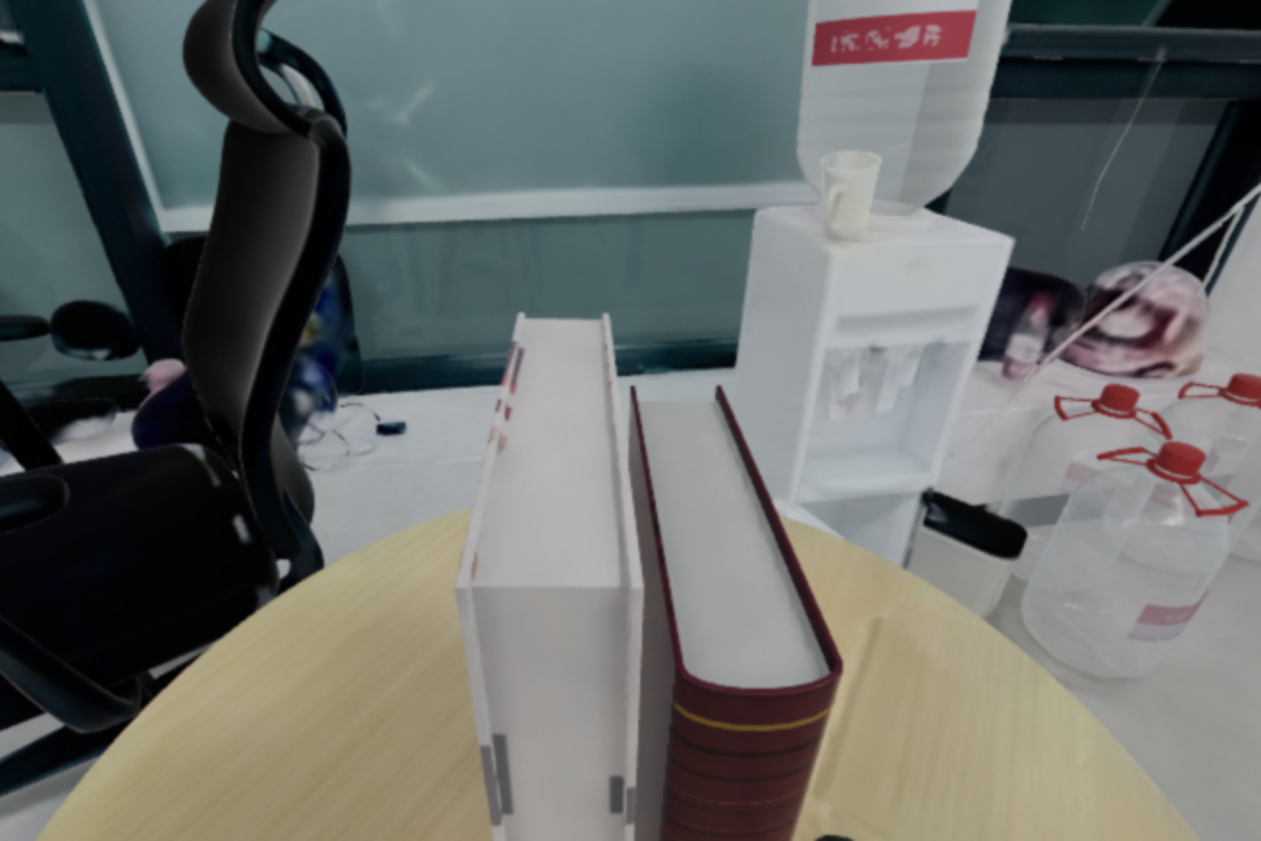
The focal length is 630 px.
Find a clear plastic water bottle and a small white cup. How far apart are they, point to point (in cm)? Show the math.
Clear plastic water bottle: at (1130, 539), depth: about 111.3 cm
Small white cup: at (841, 186), depth: about 85.5 cm
Gap in the image plane: about 80.0 cm
Depth gap = 111.3 - 85.5 = 25.8 cm
Straight-line distance = sqrt(gap in the image plane^2 + depth gap^2) = sqrt(80.0^2 + 25.8^2) = 84.1 cm
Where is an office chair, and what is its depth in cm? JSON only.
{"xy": [8, 591], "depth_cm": 79.0}
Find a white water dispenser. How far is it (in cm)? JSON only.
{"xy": [885, 37], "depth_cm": 81.1}
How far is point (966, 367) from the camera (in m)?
1.05
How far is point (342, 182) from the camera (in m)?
0.70
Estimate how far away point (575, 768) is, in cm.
16.7
